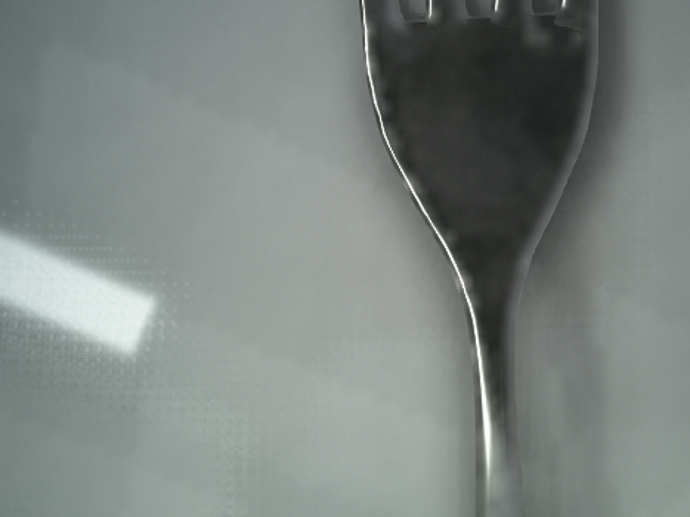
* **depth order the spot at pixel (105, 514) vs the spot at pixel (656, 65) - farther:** spot at pixel (105, 514)
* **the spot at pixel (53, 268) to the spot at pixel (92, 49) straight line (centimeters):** 2.5
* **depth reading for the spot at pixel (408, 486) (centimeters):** 15.2
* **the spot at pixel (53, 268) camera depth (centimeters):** 14.2
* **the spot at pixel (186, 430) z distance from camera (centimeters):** 14.9
